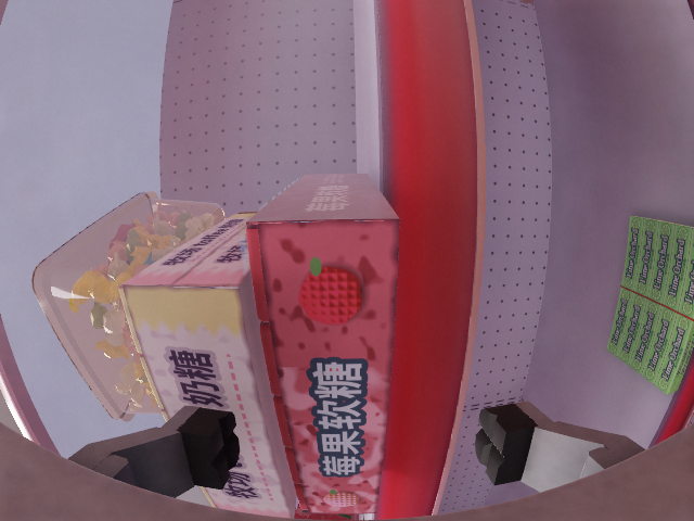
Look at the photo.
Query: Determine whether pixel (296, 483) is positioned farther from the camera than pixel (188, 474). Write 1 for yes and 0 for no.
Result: 1
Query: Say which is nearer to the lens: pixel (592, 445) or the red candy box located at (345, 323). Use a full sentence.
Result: Between pixel (592, 445) and the red candy box located at (345, 323), the one more in the foreground is pixel (592, 445).
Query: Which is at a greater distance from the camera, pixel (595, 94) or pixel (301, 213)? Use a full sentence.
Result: From the camera's viewpoint, the farther of pixel (595, 94) and pixel (301, 213) is pixel (595, 94).
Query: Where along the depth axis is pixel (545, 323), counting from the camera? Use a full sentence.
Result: The estimated depth of pixel (545, 323) from the camera is 17.3 in.
